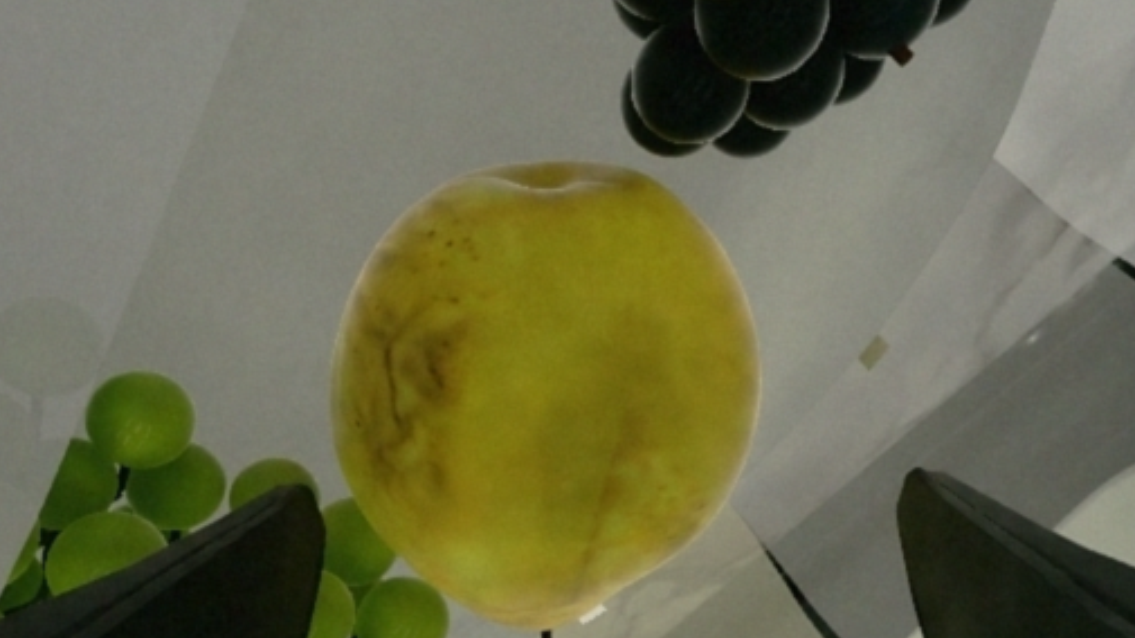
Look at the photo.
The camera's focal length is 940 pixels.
The width across the yellow fake fruit seen at (473, 443) works out to 0.068 metres.
